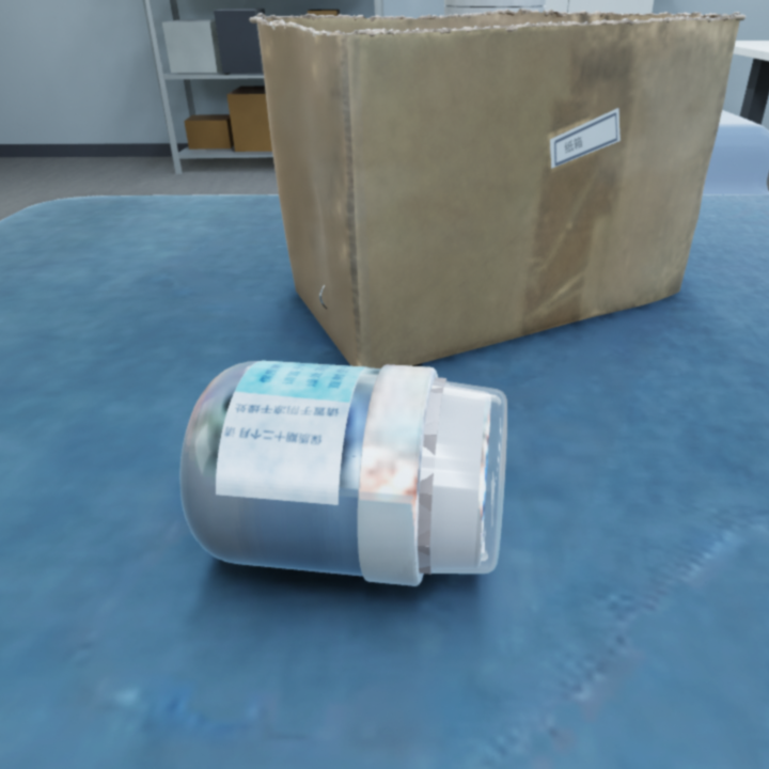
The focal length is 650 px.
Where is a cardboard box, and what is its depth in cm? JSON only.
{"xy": [435, 228], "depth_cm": 30.2}
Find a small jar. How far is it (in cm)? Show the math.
Position in the image: (278, 504)
Opposite edges: (267, 567), (285, 362)
Size in the image = sqrt((285 - 267)^2 + (567 - 362)^2) = 206 px
Real size ≈ 6.2 cm
Distance from the camera = focal length * real size / size in the image = 650 * 6.2 / 206 = 19.6 cm
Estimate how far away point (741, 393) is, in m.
0.32
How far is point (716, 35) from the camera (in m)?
0.33
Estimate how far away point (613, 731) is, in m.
0.17
